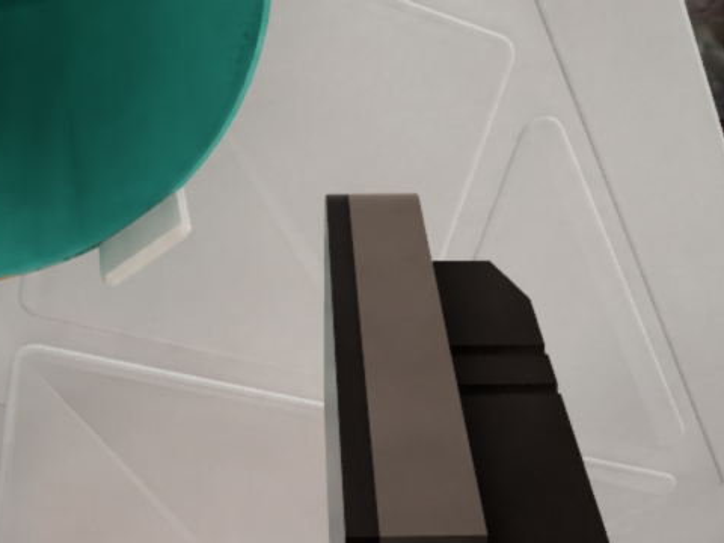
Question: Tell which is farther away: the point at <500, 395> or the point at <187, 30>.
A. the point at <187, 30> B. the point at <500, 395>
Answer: A

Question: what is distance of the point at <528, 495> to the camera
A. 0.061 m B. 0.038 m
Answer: A

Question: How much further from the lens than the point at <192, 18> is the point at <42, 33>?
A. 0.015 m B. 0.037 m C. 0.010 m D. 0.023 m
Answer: B

